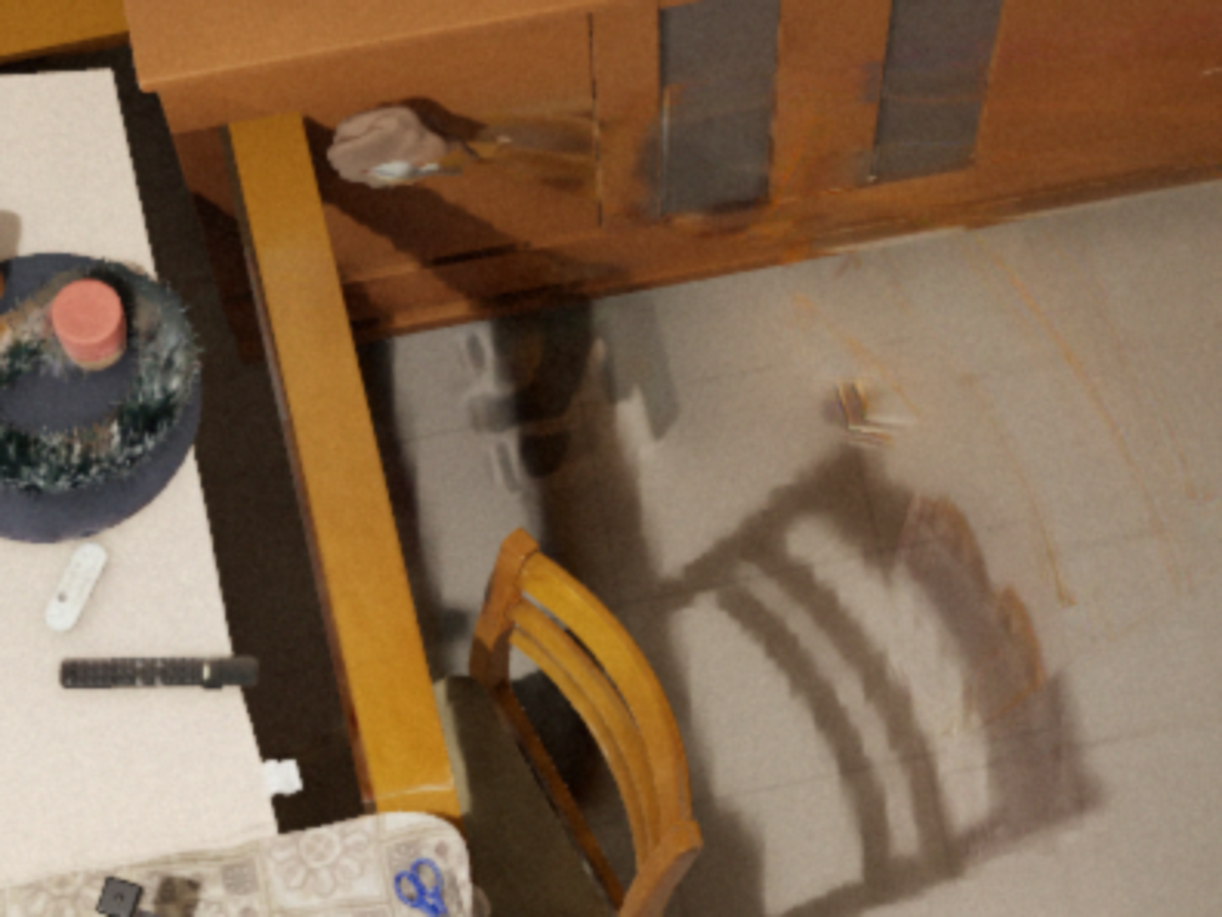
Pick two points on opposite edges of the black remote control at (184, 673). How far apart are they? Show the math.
True size ≈ 23.0 cm
Edge pixels: (59, 676), (259, 672)
Size in pixels = √((259 − 59)² + (676 − 672)²) = 200 px
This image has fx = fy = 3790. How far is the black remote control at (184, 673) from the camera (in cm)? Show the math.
Distance from the camera = focal length × true size ÷ size in pixels = 3790 × 23.0 ÷ 200 = 435.9 cm
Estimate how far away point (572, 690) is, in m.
4.518
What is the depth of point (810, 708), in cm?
517.5
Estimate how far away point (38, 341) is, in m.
4.472
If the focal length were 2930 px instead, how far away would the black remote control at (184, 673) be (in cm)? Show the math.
Distance from the camera = focal length × true size ÷ size in pixels = 2930 × 23.0 ÷ 200 = 336.9 cm
